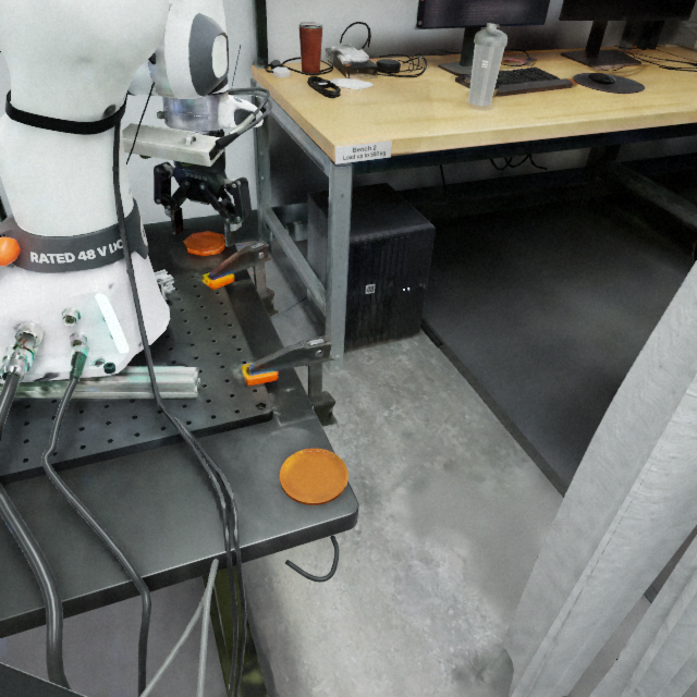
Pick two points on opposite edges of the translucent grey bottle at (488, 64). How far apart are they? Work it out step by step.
Physical size: about 8.3 cm
Edge pixels: (472, 62), (499, 66)
Apparent size = sqrt((499 - 472)^2 + (66 - 62)^2) = 27 px
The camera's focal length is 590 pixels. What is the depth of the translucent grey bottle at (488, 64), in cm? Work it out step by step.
Depth = focal length * physical size / apparent size = 590 * 8.3 / 27 = 181.4 cm
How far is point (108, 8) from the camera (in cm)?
40.5
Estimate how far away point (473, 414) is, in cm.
186.4
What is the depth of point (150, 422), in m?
0.60
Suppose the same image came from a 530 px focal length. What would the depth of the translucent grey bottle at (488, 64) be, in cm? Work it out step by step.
Depth = focal length * physical size / apparent size = 530 * 8.3 / 27 = 162.9 cm
